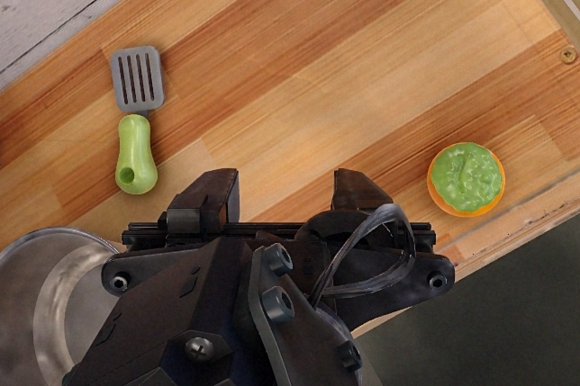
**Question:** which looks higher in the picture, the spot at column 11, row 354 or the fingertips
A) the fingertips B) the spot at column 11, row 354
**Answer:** A)

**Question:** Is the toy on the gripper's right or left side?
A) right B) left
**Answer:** A)

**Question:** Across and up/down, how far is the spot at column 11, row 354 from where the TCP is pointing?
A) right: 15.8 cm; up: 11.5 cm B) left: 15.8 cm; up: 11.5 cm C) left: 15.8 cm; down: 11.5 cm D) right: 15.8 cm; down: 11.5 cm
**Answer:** C)

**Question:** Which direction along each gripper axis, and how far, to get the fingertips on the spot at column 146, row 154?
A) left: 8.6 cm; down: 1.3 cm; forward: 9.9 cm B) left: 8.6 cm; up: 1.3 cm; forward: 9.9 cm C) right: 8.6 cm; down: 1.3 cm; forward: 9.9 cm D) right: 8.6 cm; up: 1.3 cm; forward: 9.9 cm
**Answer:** A)

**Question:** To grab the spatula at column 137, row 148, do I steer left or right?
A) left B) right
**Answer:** A)

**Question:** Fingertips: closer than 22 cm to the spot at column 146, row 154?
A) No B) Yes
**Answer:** B)

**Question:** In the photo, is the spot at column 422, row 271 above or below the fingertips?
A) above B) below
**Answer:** B)

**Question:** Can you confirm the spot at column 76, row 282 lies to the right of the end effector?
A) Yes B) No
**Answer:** B)

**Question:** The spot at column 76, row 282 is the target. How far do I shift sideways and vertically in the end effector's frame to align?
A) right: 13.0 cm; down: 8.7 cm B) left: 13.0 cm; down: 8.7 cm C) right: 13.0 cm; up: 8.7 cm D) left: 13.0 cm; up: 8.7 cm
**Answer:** B)

